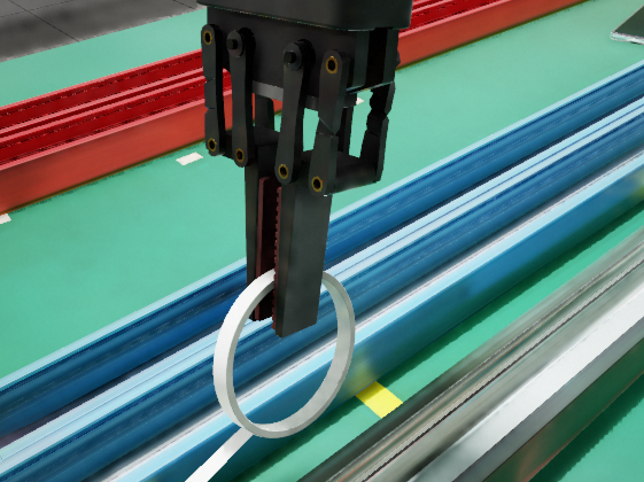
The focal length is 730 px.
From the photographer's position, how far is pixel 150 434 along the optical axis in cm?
45.2

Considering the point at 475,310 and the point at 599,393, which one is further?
the point at 475,310

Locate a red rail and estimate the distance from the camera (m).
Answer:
(78, 161), 0.697 m

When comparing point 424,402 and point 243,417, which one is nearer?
point 243,417

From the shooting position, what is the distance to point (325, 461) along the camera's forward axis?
0.379m

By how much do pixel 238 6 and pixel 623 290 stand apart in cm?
39.1

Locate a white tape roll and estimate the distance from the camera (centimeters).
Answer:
[303, 417], 36.2 centimeters

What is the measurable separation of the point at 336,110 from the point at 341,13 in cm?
3.5

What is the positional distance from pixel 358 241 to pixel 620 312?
0.211 meters

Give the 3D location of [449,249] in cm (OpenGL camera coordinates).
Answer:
(10.3, -0.7, -58.8)

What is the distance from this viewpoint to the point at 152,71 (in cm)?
85.2

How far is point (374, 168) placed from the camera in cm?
30.0

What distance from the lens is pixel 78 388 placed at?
1.572 ft

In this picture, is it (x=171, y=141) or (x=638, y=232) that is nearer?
(x=638, y=232)

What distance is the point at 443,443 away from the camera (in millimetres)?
438

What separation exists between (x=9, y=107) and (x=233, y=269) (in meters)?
0.389

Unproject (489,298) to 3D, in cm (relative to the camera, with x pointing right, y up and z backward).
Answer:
(12.5, -4.3, -54.2)

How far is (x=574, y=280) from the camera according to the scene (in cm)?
49.4

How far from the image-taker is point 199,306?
1.702ft

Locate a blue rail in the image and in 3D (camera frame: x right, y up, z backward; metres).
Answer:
[481, 166], at (0.148, 0.069, -0.676)
